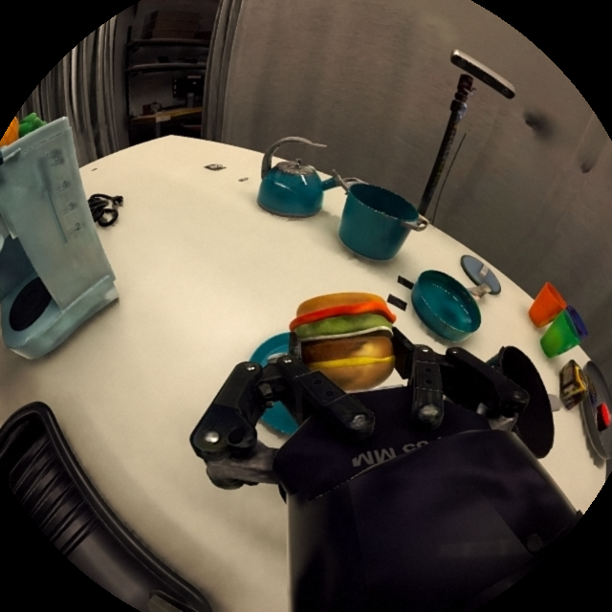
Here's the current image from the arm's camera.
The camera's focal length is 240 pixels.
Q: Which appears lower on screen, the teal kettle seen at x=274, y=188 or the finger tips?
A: the finger tips
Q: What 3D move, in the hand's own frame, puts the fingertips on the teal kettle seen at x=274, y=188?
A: left 66 mm; up 152 mm; forward 241 mm
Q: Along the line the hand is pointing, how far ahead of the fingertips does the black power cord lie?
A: roughly 123 mm
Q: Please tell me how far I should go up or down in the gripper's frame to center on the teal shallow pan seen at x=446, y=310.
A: down 21 mm
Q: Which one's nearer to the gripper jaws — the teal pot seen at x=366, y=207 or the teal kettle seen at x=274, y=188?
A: the teal pot
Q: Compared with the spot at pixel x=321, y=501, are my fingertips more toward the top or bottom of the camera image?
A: top
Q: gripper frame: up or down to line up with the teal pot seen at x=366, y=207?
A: up
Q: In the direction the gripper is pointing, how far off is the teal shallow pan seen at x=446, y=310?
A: roughly 125 mm
